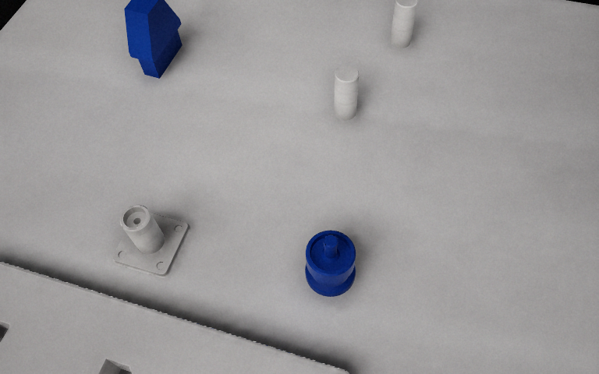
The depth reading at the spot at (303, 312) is 14 cm.
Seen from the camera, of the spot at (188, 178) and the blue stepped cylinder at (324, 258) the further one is the spot at (188, 178).
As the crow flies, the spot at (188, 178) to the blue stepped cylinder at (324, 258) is 6 cm.
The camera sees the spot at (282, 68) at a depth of 19 cm.
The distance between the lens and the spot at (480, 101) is 18 cm.
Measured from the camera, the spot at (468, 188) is 16 cm away.
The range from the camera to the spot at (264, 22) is 20 cm.
